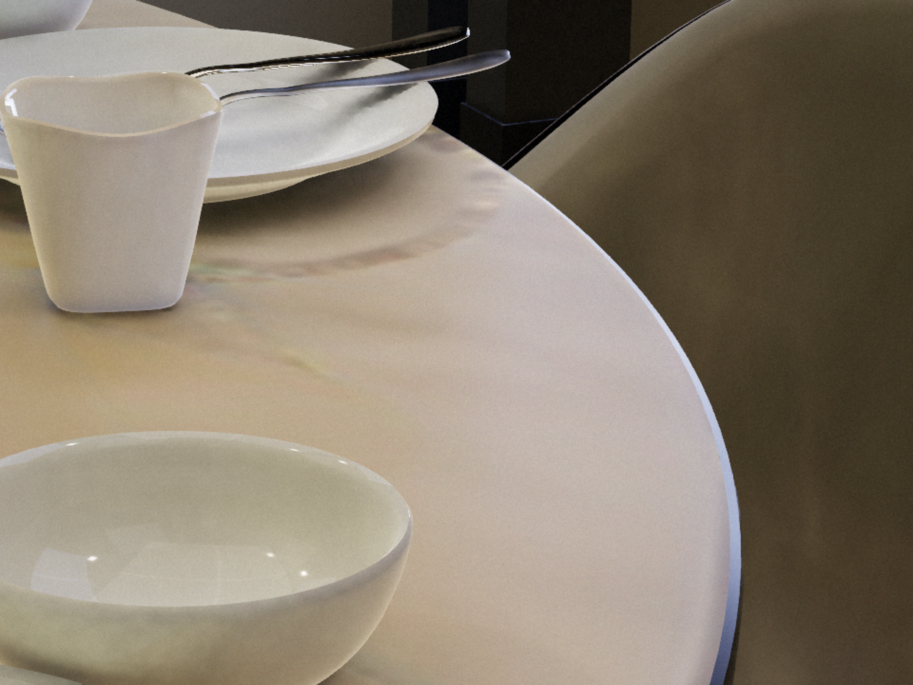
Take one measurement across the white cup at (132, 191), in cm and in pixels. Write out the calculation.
Actual size ≈ 5.8 cm
Edges: (23, 195), (205, 189)
Size in the image = sqrt((205 - 23)^2 + (195 - 189)^2) = 182 px
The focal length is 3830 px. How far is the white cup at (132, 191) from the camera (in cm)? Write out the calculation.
Distance from the camera = focal length * actual size / size in the image = 3830 * 5.8 / 182 = 122.1 cm
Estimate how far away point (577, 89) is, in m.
2.060
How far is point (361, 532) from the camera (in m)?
0.973
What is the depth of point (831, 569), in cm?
169.7
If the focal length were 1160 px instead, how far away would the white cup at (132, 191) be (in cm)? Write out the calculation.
Distance from the camera = focal length * actual size / size in the image = 1160 * 5.8 / 182 = 37.0 cm
